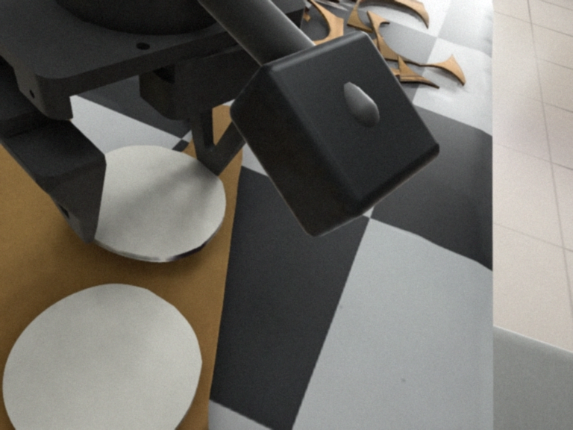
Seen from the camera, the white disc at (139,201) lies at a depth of 23 centimetres.
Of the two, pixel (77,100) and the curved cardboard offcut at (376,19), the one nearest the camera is pixel (77,100).
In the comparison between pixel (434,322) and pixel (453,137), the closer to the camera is pixel (434,322).
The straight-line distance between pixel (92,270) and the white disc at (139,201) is 4 centimetres.
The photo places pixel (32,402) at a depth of 17 centimetres.
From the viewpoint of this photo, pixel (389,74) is 13 centimetres away.
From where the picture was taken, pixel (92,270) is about 22 centimetres away.
